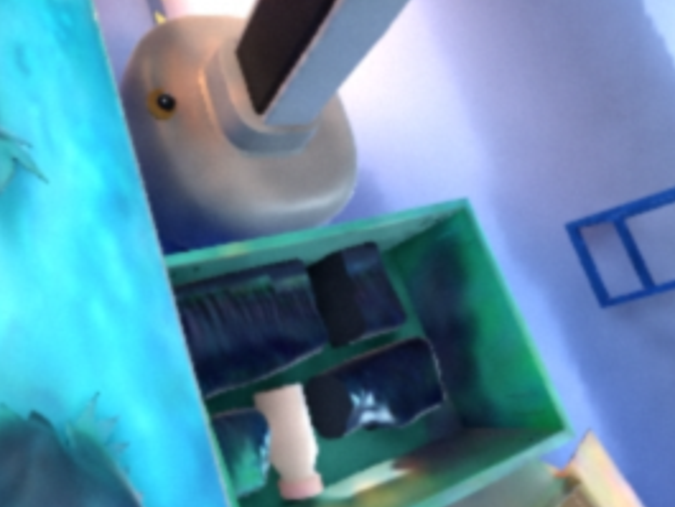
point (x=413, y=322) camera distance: 1058 mm
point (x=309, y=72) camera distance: 908 mm
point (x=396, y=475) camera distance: 819 mm
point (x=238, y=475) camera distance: 607 mm
